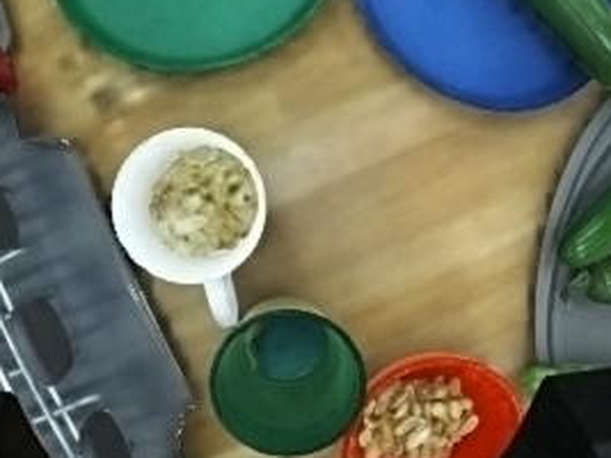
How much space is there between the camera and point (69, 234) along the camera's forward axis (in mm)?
327

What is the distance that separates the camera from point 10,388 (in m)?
0.232

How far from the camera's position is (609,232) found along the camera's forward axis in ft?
1.076

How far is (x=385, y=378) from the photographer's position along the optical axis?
0.310 m

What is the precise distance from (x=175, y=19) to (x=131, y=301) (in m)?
0.172

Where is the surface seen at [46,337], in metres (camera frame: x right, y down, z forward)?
(-0.110, 0.047, 0.233)

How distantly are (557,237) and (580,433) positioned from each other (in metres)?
0.340

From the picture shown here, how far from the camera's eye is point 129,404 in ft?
1.097

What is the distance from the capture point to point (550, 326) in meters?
0.363

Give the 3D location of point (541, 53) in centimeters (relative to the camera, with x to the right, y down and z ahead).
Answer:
(15.4, -11.2, 35.1)

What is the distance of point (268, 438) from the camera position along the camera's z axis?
28.8 centimetres

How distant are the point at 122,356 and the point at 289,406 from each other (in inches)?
4.05

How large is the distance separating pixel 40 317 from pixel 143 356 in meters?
0.106

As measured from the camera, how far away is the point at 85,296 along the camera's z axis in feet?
1.081
